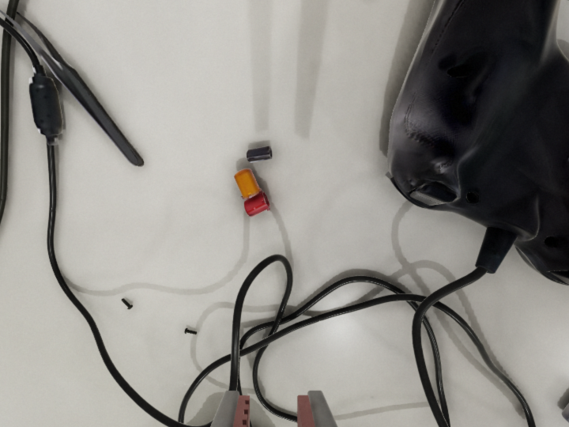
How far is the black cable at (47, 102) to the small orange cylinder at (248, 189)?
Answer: 12.4 centimeters
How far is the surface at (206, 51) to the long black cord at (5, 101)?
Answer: 12.9 centimeters
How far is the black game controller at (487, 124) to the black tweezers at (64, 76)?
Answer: 20.6 centimeters
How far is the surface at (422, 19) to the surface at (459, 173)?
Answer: 7.6 centimeters
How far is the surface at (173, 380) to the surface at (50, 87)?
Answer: 21.5 centimeters
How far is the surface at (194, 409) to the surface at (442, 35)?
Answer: 28.2 centimeters
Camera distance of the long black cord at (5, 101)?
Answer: 16.9 centimeters
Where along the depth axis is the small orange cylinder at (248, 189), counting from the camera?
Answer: 16.2 centimeters
